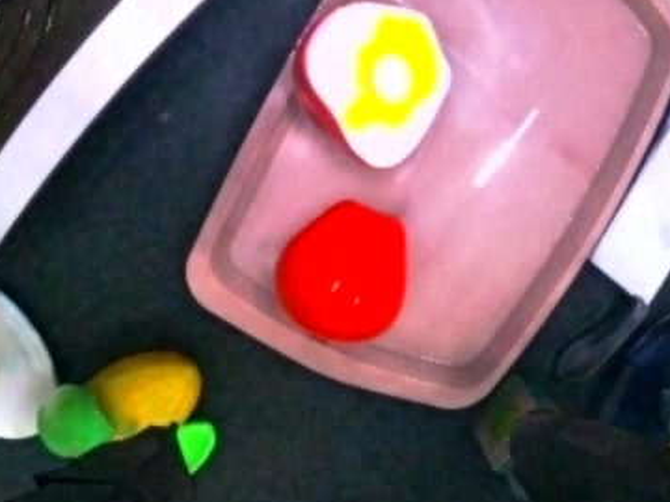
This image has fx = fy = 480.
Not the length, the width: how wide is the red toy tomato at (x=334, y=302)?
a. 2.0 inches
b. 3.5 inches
a

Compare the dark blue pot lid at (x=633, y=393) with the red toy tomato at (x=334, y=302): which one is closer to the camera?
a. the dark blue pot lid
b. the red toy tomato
b

